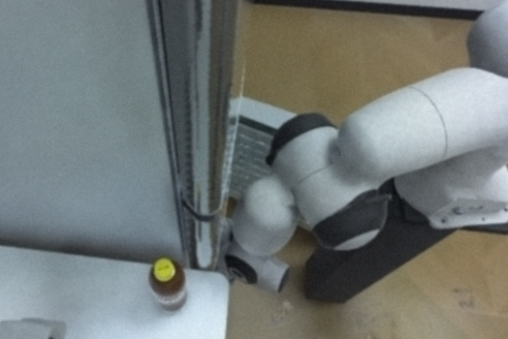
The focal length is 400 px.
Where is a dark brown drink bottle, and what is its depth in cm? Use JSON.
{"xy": [173, 302], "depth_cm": 74.9}
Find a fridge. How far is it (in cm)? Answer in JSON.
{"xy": [218, 8], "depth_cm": 27.1}
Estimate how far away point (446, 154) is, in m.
0.514
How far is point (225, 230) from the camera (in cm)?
105.4
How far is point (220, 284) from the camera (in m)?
0.842
